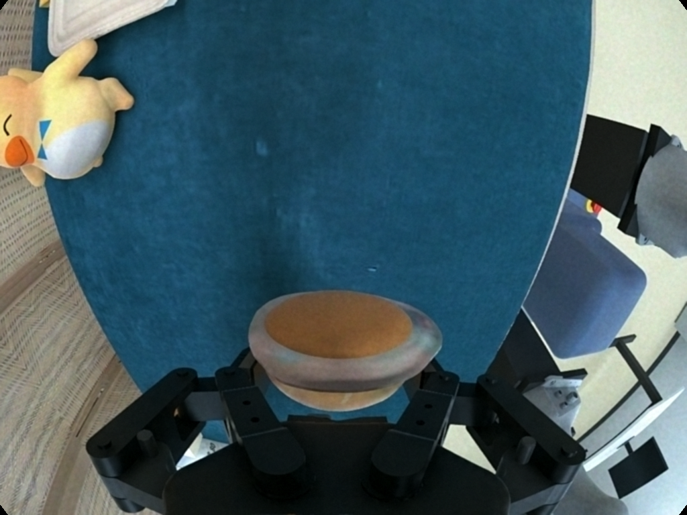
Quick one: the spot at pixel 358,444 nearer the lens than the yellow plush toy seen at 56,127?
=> Yes
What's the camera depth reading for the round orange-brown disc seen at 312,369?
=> It's about 3.7 inches away.
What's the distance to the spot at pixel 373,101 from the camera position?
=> It's about 9.3 inches away.
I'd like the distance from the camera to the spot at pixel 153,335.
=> That's 15.6 inches.
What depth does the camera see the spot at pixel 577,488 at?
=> Looks like 10.4 inches.
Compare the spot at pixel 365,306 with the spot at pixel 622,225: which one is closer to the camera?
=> The nearer one is the spot at pixel 365,306.
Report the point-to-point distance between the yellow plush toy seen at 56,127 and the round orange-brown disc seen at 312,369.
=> It comes to 11.3 inches.
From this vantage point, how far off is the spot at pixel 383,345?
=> It's roughly 4.2 inches from the lens.
